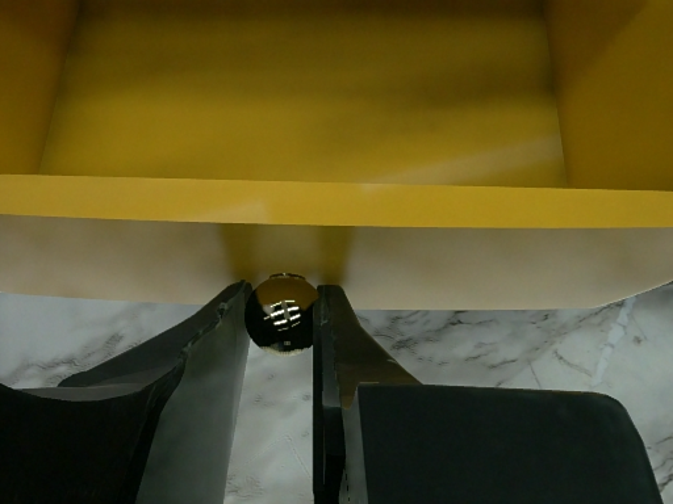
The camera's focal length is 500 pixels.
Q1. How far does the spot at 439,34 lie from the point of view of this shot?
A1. 212 mm

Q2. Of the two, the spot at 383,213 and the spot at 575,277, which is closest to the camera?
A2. the spot at 383,213

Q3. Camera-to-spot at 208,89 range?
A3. 202 mm

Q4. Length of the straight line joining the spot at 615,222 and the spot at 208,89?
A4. 159 mm

